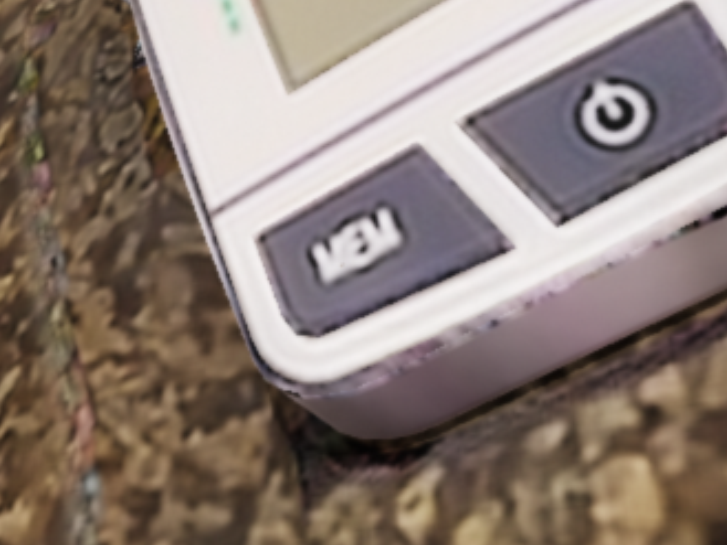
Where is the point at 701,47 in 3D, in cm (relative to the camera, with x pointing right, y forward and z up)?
(4.7, 16.9, 3.2)

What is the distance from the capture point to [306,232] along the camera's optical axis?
0.615 feet

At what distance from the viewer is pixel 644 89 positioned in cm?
17.1

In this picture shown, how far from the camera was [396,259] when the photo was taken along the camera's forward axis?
0.590 ft

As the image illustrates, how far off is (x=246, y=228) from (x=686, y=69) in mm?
71

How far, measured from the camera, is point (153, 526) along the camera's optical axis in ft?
0.719

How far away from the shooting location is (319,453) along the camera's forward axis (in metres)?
0.209

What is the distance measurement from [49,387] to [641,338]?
12.4 centimetres

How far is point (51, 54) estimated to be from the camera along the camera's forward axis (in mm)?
303

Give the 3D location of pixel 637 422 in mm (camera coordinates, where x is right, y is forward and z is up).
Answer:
(40, 185, -22)

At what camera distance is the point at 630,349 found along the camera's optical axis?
0.191 metres

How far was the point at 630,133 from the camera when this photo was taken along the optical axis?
170mm

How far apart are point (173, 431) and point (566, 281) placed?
0.293 ft

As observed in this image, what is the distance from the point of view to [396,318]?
179mm

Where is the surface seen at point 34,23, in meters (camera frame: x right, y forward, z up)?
(-0.090, 0.314, 0.068)
